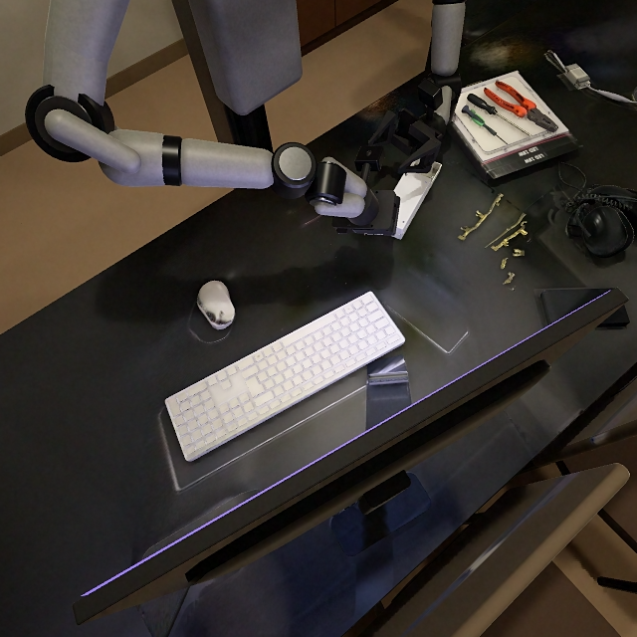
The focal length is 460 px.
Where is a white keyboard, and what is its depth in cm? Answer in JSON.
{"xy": [270, 390], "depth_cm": 81.0}
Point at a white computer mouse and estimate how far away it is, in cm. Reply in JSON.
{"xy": [222, 317], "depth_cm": 87.4}
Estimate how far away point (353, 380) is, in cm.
83.3
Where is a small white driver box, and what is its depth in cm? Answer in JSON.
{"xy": [577, 77], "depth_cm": 109.0}
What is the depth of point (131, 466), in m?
0.792
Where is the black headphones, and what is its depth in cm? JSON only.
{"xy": [615, 231], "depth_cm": 85.2}
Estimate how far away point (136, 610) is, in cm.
70.1
